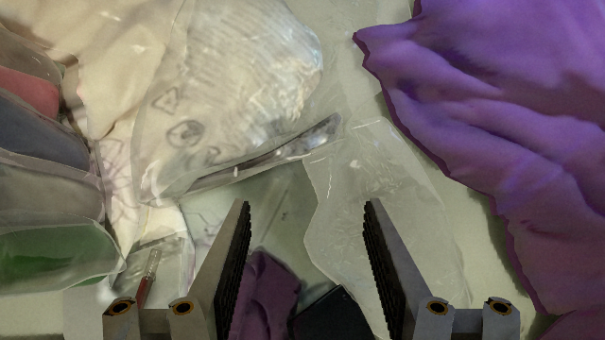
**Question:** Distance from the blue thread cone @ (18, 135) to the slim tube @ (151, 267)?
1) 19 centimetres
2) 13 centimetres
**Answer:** 2)

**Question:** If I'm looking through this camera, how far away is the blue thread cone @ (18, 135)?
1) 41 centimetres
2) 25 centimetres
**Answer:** 2)

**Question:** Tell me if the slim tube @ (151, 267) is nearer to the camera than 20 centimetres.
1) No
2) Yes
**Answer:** 1)

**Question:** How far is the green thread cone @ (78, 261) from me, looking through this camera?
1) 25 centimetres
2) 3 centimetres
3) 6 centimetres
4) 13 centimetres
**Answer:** 1)

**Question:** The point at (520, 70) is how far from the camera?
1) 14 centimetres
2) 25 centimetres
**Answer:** 2)

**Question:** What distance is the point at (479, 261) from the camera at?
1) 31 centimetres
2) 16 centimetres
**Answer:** 1)

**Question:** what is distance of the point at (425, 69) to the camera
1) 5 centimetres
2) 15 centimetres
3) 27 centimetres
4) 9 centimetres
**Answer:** 3)

